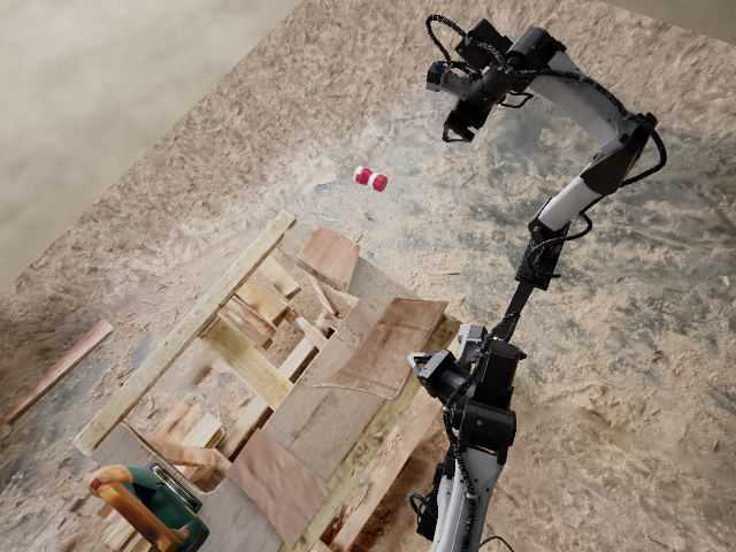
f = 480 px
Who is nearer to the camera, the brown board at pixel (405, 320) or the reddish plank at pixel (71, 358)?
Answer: brown board
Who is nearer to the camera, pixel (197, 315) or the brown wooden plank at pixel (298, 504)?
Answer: brown wooden plank at pixel (298, 504)
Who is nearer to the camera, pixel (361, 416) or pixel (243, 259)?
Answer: pixel (361, 416)
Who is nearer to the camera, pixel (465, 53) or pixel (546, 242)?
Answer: pixel (465, 53)
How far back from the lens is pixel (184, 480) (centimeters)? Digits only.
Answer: 102.9
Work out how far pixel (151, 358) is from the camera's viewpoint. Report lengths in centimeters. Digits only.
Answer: 115.6
